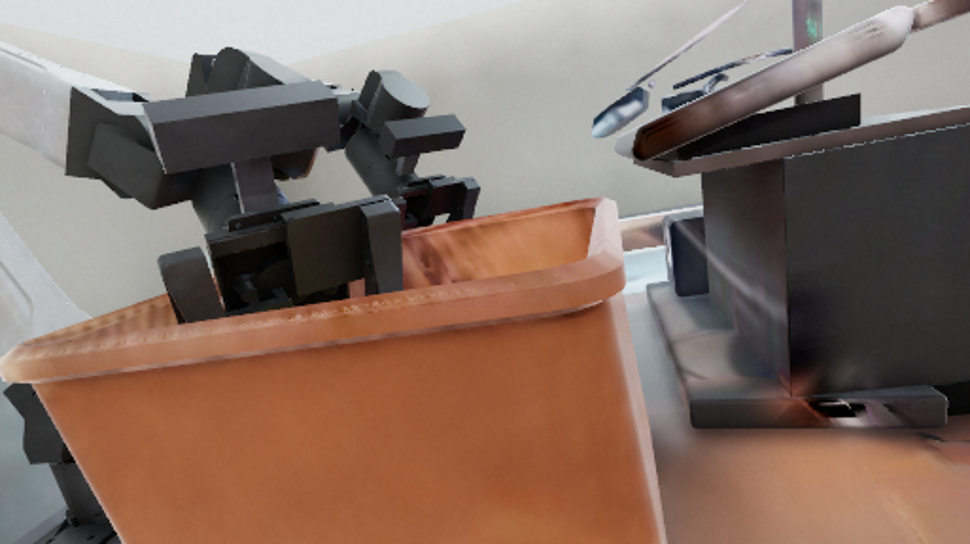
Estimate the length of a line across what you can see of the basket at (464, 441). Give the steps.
Actual size ~ 27.0 cm
Edges: (100, 503), (648, 421)
Apparent size = sqrt((648 - 100)**2 + (503 - 421)**2) = 554 px
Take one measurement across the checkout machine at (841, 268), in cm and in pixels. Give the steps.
Actual size ~ 19.8 cm
Edges: (829, 132), (856, 428)
Apparent size = sqrt((856 - 829)**2 + (428 - 132)**2) = 297 px
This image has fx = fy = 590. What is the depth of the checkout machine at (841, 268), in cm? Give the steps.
Depth = focal length * actual size / apparent size = 590 * 19.8 / 297 = 39.3 cm
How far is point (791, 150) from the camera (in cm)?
37.8
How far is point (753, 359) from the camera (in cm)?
50.3
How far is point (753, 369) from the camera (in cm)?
48.4
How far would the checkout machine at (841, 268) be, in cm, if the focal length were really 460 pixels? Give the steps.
Depth = focal length * actual size / apparent size = 460 * 19.8 / 297 = 30.7 cm
